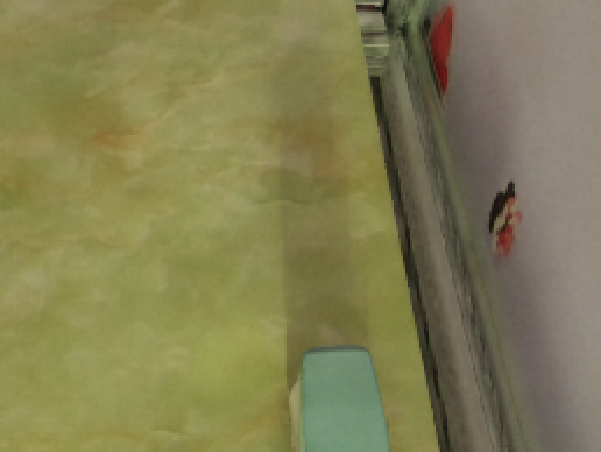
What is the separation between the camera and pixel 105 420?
0.300 meters

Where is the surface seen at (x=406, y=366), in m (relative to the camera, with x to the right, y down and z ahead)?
(0.051, 0.069, 0.329)

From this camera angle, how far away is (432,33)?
546 millimetres

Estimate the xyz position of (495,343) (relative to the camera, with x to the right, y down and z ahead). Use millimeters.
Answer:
(112, 69, 399)

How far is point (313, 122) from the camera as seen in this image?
42.3cm

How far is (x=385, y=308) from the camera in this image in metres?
0.348

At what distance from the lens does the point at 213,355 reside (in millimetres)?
324

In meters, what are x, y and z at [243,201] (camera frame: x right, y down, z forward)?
(-0.033, -0.014, 0.382)

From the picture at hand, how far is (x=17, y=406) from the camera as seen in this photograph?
0.985ft

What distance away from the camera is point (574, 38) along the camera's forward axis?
0.336 m

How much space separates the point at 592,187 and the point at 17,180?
0.993 feet

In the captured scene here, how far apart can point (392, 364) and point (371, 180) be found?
4.59 inches

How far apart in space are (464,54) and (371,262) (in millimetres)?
192

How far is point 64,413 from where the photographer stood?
30.0 cm

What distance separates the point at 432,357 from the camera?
15.71 inches
